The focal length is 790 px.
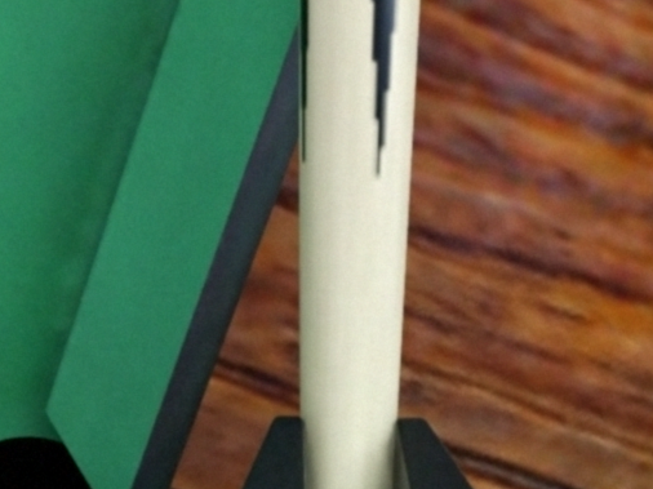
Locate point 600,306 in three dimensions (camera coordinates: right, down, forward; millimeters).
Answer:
(84, 20, 249)

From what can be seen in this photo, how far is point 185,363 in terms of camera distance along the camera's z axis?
0.151 meters

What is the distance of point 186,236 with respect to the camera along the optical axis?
148 mm

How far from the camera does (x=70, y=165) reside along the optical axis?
15.6cm

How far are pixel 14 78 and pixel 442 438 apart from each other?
6.37 inches

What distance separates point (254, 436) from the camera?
23.0 centimetres

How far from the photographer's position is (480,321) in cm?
24.1

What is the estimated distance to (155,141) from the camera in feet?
0.477

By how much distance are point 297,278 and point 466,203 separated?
0.177ft

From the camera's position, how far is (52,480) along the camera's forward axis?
7.47 inches

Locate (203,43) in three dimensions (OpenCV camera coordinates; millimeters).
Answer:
(-22, -36, 145)

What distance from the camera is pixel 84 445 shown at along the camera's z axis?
0.149 metres

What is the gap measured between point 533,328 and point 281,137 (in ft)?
0.419

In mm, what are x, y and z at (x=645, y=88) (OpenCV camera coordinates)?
(92, -44, 242)

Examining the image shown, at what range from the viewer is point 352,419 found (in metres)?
0.104
